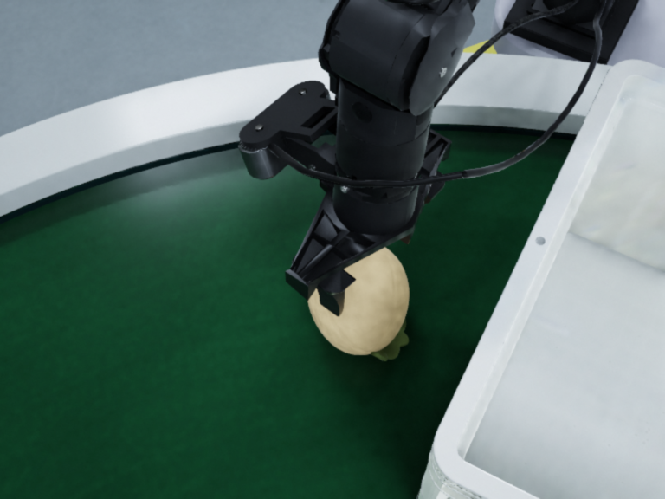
(1) Is the distance from the camera to point (229, 350) smaller than the distance from the camera to point (313, 27)?
Solution: Yes.
(2) Where along the depth axis is point (190, 178), counting from the camera? Tell me briefly.
Solution: 31.1 inches, roughly.
(3) Can you tell how far point (403, 175) is from the camera? Tell me briefly.
Solution: 20.6 inches or so.
(4) Which is closest to the camera between point (91, 195) and point (119, 471)? Tell me briefly.
Solution: Point (119, 471) is nearer the lens.
(5) Distance between point (119, 471) and point (190, 178) please
Tell me briefly.
Solution: Straight line: 10.7 inches.
(6) I want to know how far point (602, 242) is from the camera. Tell me briefly.
Solution: It's 28.7 inches away.
